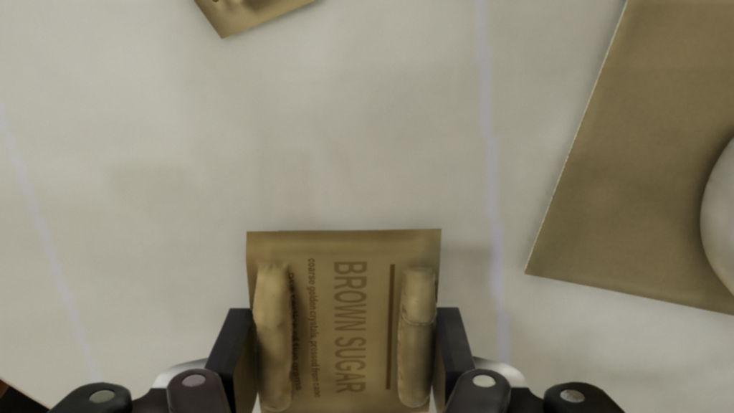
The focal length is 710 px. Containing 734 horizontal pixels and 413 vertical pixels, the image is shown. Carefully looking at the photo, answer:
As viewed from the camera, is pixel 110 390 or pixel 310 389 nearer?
pixel 110 390

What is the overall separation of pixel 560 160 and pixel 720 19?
0.192 ft

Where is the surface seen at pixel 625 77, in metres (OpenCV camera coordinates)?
(0.075, -0.037, 0.207)

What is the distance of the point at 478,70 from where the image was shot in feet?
0.683

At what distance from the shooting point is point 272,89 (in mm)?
210

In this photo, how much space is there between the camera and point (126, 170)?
221 mm

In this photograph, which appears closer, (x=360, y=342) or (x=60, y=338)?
(x=360, y=342)

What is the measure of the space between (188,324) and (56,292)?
0.045m

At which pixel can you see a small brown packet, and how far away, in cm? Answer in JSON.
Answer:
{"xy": [316, 307], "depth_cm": 19.6}

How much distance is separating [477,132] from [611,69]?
0.042 meters

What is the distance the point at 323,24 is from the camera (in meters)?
0.202

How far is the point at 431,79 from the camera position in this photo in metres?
0.209

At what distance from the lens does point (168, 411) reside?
0.157 metres

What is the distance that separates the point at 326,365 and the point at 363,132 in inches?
2.76

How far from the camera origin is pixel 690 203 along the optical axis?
225 mm

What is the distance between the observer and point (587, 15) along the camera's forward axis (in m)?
0.201

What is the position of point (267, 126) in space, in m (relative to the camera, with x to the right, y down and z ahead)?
(-0.030, -0.024, 0.215)

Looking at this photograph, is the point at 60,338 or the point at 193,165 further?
the point at 60,338
